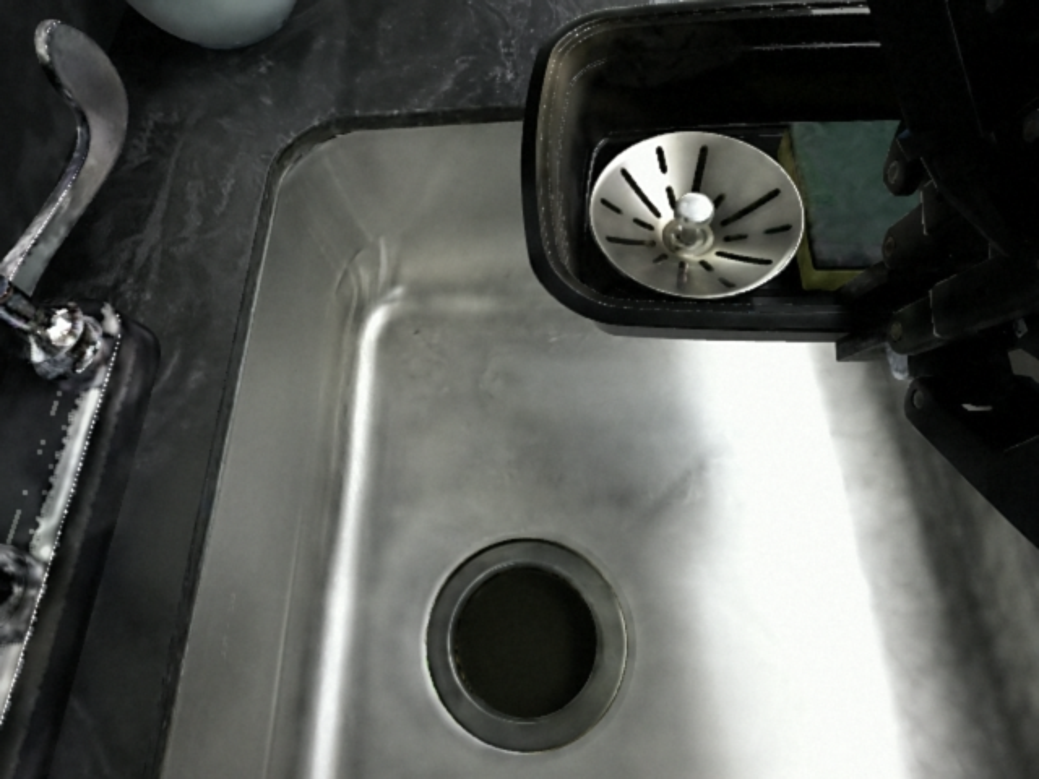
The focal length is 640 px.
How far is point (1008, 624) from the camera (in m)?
0.35
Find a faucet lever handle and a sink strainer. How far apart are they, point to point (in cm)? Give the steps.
Faucet lever handle: at (86, 73), depth ≈ 24.6 cm
Sink strainer: at (729, 218), depth ≈ 26.5 cm
Offset across the image ≈ 25.8 cm
Depth offset = 26.5 − 24.6 = 1.9 cm
Total distance = √(offset across the image² + depth offset²) = √(25.8² + 1.9²) = 25.9 cm
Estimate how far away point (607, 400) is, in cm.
43.1
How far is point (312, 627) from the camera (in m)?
0.36
